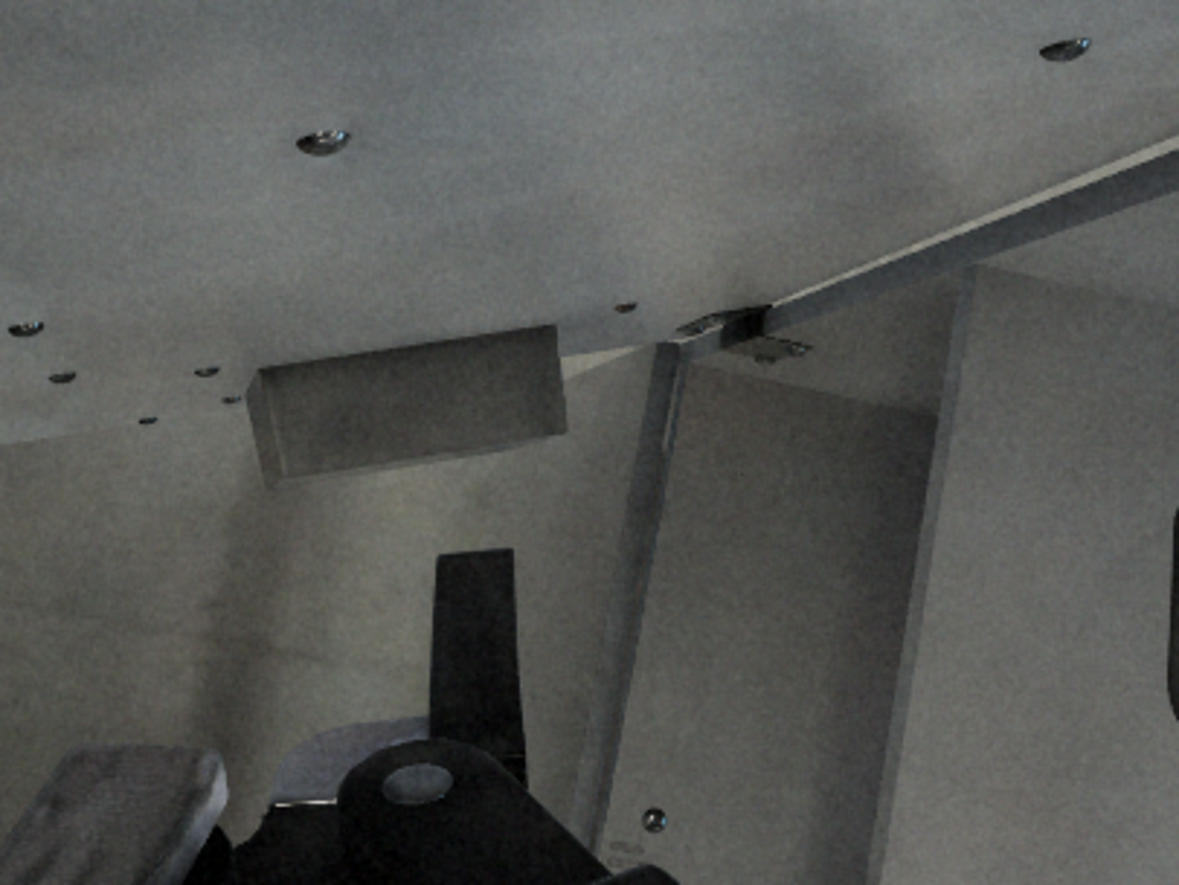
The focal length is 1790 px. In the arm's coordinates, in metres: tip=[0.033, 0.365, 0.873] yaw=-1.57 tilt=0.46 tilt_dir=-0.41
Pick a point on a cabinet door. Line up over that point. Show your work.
Cabinet door: at (503, 126)
Going straight down, the gripper lands at: (285, 552)
Gap right in the picture ≈ -0.017 m, after correcting for the viewing angle (in raw pixels, the point is right of the landing spot)
Gap up in the picture ≈ 0.057 m
Picture right, in the arm's axes = (cos(yaw), sin(yaw)) = (cos(-1.57), sin(-1.57)) = (0.001, -1.000)
Picture up, in the arm's axes = (-sin(yaw), cos(yaw)) = (1.000, 0.001)
Move = gap right × picture right + gap up × picture up = -0.017 × (0.001, -1.000) + 0.057 × (1.000, 0.001) = (0.057, 0.017) m
Target = tip + move = (0.033, 0.365) + (0.057, 0.017) = (0.090, 0.382) m
Length of the move = √(0.057² + 0.017²) = 0.059 m
Lined up before moving (within 0.02 m)? 0.059 ≥ 0.02, so no
